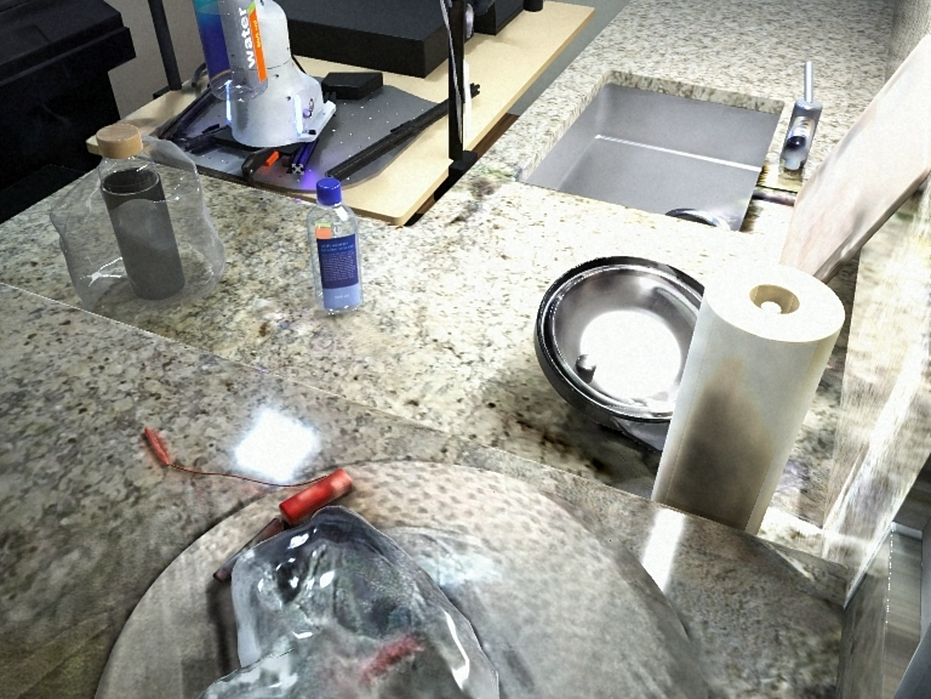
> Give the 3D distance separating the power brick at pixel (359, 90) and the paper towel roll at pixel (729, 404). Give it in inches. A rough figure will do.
50 inches
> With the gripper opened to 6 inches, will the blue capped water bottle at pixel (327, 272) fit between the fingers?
yes
